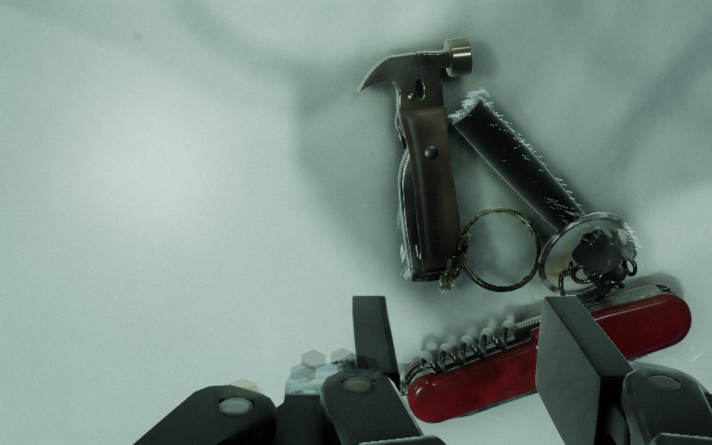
[request] Estimate depth: the black key fob at 580,239. No need to be exact.
[reply] 24 centimetres
[request] Depth of the hammer keychain at 418,90 from the viewer? No need to be exact.
[reply] 23 centimetres
[request] What distance separates the surface at 679,140 from the hammer keychain at 418,90? No need to be exact.
[reply] 8 centimetres
[request] Tell me how far it is between the surface at 46,328 and the black key fob at 580,239. No need to be exact.
[reply] 17 centimetres
